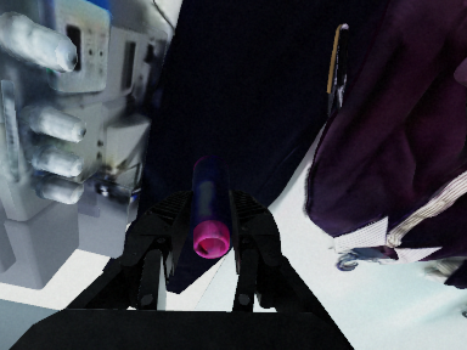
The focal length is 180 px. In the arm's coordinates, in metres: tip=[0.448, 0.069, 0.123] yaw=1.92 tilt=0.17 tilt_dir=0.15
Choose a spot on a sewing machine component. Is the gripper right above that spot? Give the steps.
Sewing machine component: at (129, 141)
Where the gripper would land: (219, 140)
Error right in the image ≈ -0.121 m
Error up in the image ≈ 0.012 m
Image right, in the arm's axes = (cos(yaw), sin(yaw)) = (cos(1.92), sin(1.92)) = (-0.342, 0.940)
Image up, in the arm's axes = (-sin(yaw), cos(yaw)) = (-0.940, -0.342)
Move = error right × image right + error up × image up = -0.121 × (-0.342, 0.940) + 0.012 × (-0.940, -0.342) = (0.030, -0.118) m
Target = tip + move = (0.448, 0.069) + (0.030, -0.118) = (0.478, -0.049) m
Length of the move = √(0.030² + (-0.118)²) = 0.122 m
Lined up (within 0.02 m)? 0.122 ≥ 0.02, so no
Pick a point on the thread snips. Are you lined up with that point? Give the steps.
Thread snips: at (332, 66)
Where the gripper would land: (219, 140)
Error right in the image ≈ 0.148 m
Error up in the image ≈ 0.102 m
Image right, in the arm's axes = (cos(yaw), sin(yaw)) = (cos(1.92), sin(1.92)) = (-0.342, 0.940)
Image up, in the arm's axes = (-sin(yaw), cos(yaw)) = (-0.940, -0.342)
Move = error right × image right + error up × image up = 0.148 × (-0.342, 0.940) + 0.102 × (-0.940, -0.342) = (-0.146, 0.104) m
Target = tip + move = (0.448, 0.069) + (-0.146, 0.104) = (0.302, 0.173) m
Length of the move = √((-0.146)² + 0.104²) = 0.179 m
Lined up (within 0.02 m)? 0.179 ≥ 0.02, so no
